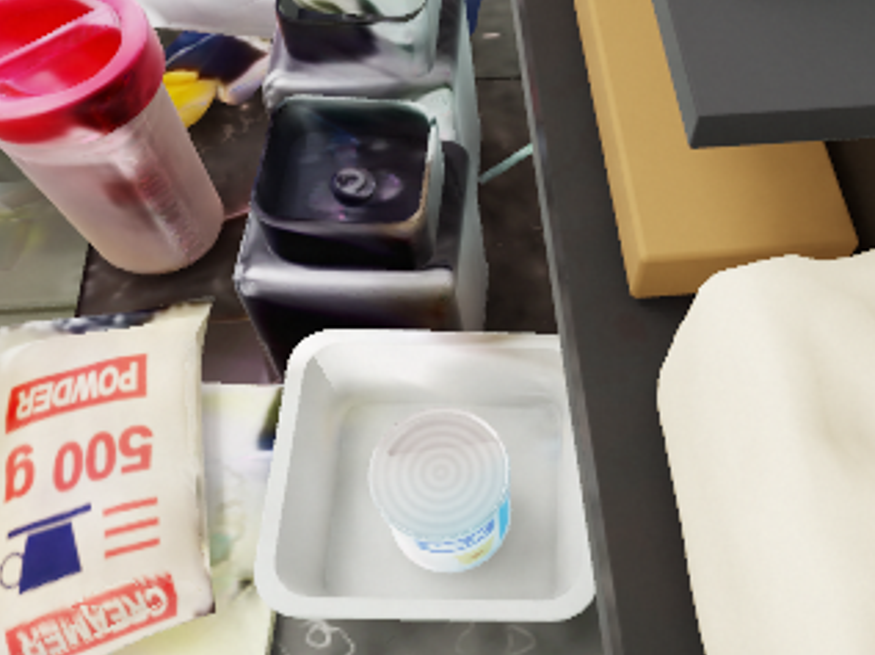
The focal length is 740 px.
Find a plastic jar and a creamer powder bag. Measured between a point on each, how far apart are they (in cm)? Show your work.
Plastic jar: pixel (128, 186), depth ≈ 68.3 cm
Creamer powder bag: pixel (62, 421), depth ≈ 41.7 cm
Gap in the image plane ≈ 23.5 cm
Depth gap = 68.3 − 41.7 = 26.6 cm
Straight-line distance = √(gap in the image plane² + depth gap²) = √(23.5² + 26.6²) = 35.5 cm
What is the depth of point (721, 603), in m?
0.205
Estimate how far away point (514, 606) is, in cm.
37.3
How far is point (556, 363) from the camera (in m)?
0.445
